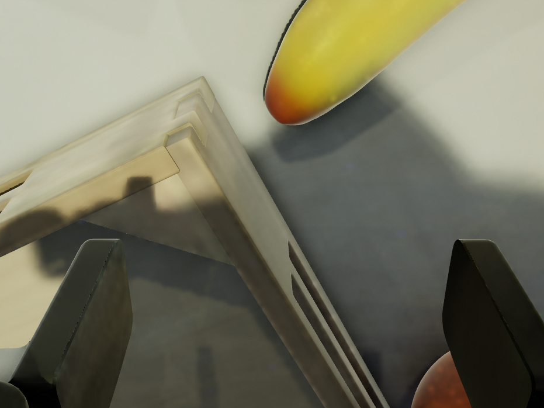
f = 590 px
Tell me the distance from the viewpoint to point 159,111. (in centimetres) 18.6 centimetres
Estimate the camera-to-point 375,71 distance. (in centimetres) 17.3 centimetres
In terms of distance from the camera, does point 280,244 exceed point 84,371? Yes
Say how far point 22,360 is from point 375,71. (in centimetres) 12.8 centimetres
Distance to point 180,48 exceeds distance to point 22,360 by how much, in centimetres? 11.7 centimetres
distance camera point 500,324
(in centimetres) 8.7 centimetres
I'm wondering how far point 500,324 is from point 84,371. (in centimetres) 6.1 centimetres
